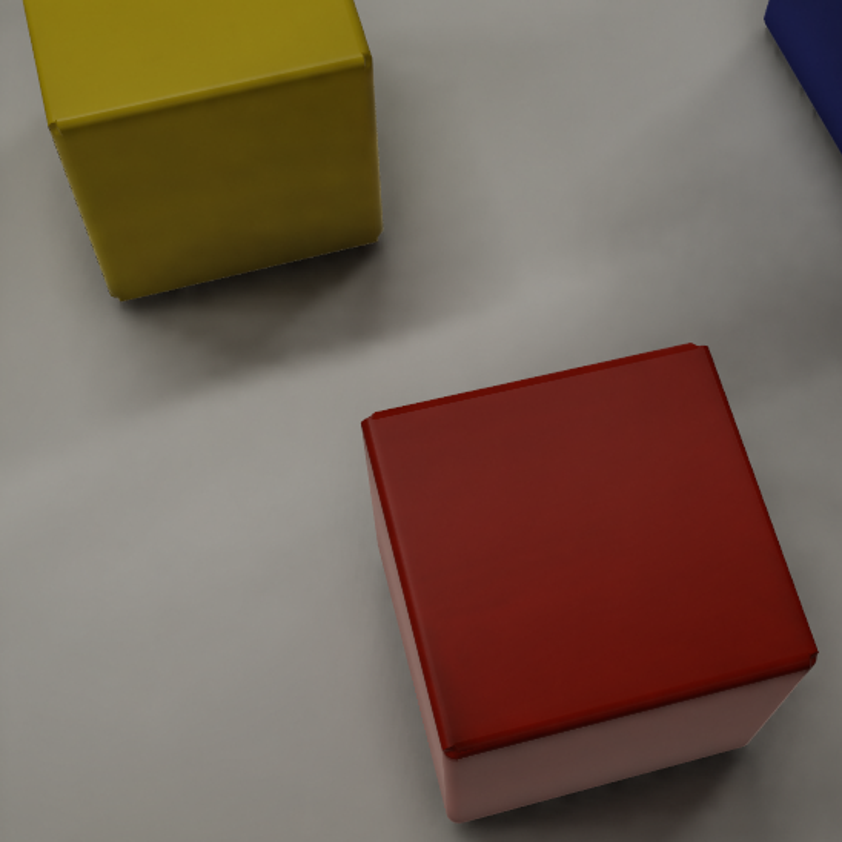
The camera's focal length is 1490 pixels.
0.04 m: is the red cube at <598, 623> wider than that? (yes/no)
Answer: yes
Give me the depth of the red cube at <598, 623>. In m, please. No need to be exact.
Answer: 0.19 m
